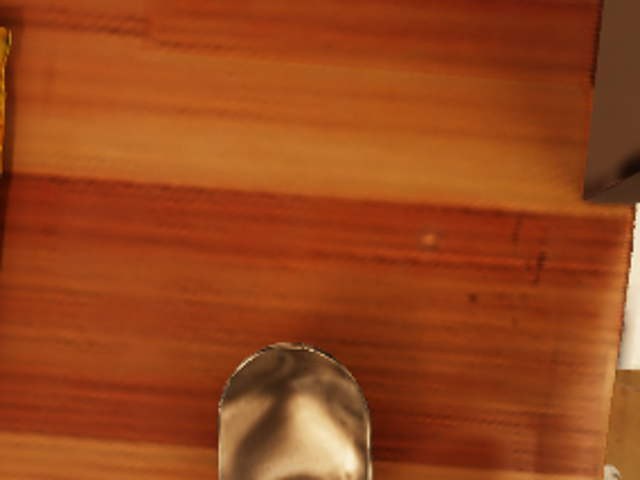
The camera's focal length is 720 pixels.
[request] Could you estimate how far the spoon located at (314, 440) is from the camera? Use inches.
[reply] 5.4
[request] So is point (185, 325) further from the camera than 4 in, would you say?
[reply] Yes
[request] From the camera, how far is point (381, 116)? Use inches.
[reply] 6.5
[request] What's the distance to point (140, 95) from the camera position? Use inches.
[reply] 6.6
[request] What's the distance from my viewpoint to point (503, 276)? Use inches.
[reply] 6.4
[request] Using depth, how far is the spoon located at (314, 440) from point (433, 300)? Use inches.
[reply] 1.8
